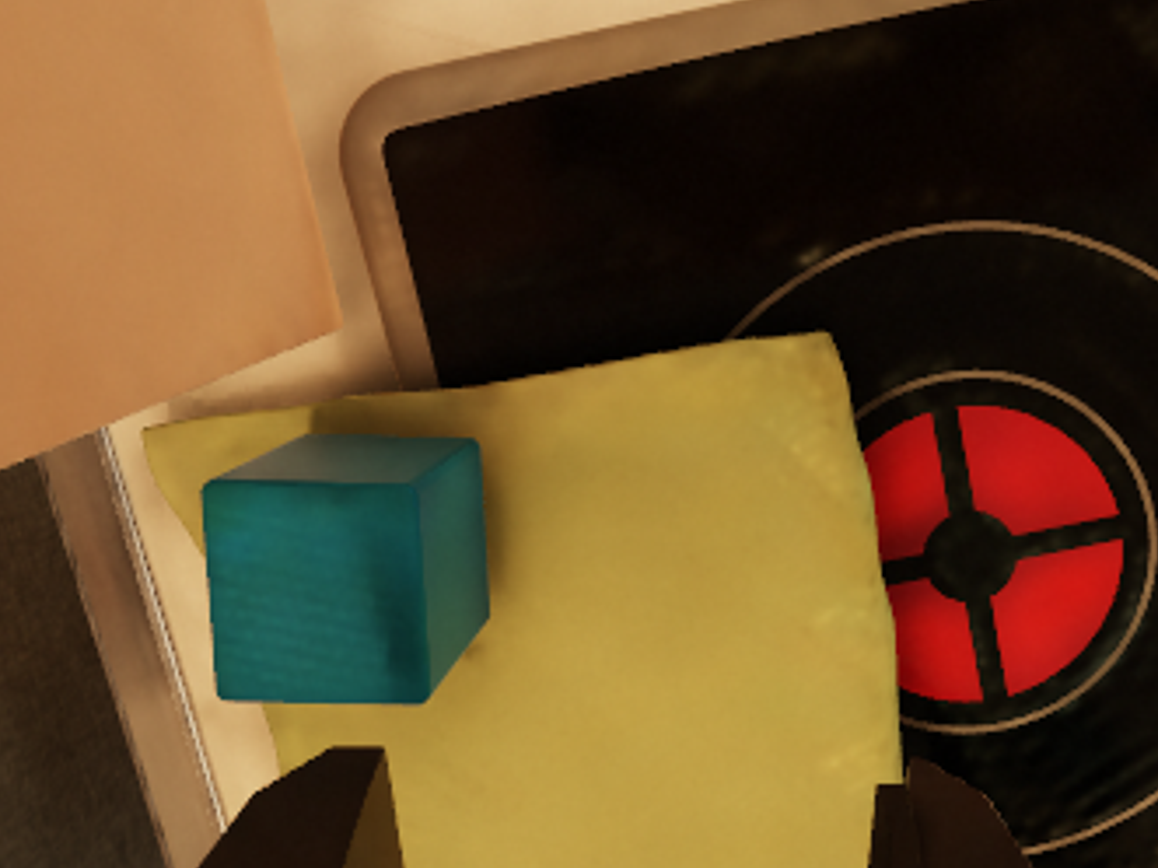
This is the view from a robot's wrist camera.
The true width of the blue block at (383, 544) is 1.5 inches.
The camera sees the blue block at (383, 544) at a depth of 5.6 inches.
